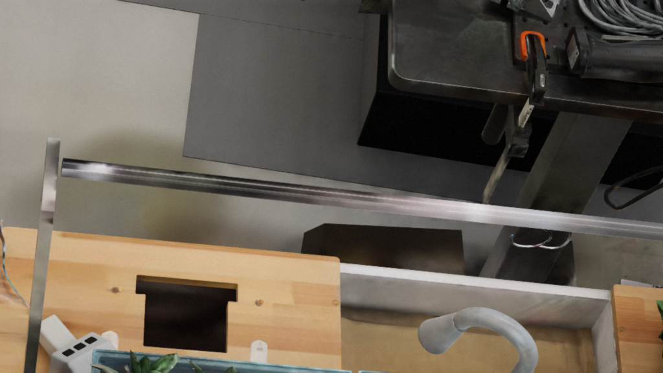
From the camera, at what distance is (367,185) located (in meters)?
2.94

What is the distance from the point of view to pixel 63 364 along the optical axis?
197.0 cm

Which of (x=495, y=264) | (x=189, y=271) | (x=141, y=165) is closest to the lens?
(x=189, y=271)

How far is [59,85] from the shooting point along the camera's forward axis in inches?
115.47

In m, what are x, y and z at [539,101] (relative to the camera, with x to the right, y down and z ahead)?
(0.238, -0.097, 2.158)

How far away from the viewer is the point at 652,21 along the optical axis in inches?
88.22

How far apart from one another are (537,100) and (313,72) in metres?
0.92

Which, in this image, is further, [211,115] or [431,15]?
[211,115]

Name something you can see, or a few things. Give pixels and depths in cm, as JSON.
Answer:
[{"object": "grey faucet", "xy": [438, 340], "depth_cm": 196.9}, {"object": "coiled grey cable", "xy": [656, 26], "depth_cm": 223.7}]

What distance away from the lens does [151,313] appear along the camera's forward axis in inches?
88.35

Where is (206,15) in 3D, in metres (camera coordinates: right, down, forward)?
(-0.202, -0.277, 3.058)

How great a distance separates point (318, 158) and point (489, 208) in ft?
4.32

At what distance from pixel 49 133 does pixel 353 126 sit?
479 mm

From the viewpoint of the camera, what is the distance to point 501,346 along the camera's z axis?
2.26 m

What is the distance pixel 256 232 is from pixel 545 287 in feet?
2.40

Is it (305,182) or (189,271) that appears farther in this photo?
(305,182)

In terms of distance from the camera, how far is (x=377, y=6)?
227.0 centimetres

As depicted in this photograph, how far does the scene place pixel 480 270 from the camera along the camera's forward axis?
289.9cm
